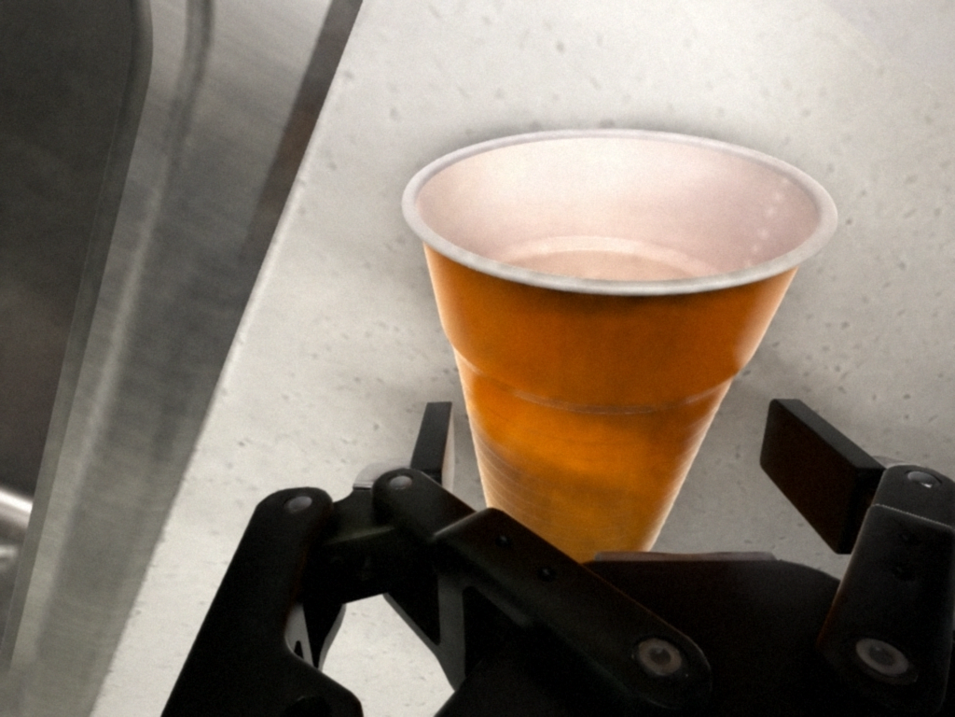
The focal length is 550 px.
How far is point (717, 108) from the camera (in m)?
0.16
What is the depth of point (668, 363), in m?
0.10
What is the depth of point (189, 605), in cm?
26.5
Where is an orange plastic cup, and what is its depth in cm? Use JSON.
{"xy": [557, 298], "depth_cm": 9.5}
